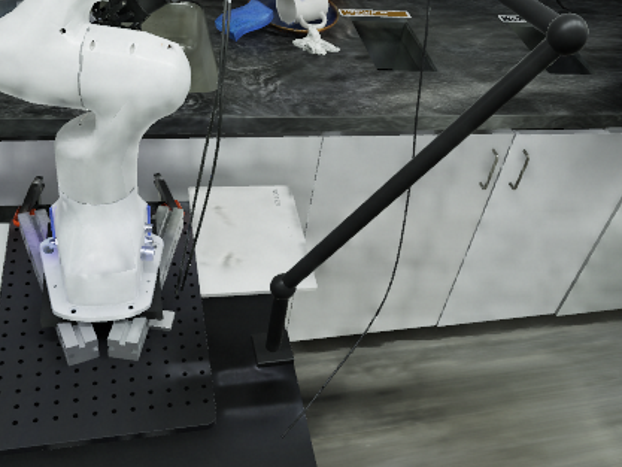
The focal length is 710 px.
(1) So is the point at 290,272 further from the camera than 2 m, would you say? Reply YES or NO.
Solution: NO
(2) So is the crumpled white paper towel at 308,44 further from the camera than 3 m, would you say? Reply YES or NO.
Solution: NO
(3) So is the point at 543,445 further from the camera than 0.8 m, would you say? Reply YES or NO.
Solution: YES
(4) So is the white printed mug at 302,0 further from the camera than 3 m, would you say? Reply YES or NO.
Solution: NO
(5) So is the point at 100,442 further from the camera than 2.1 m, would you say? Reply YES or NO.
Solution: NO
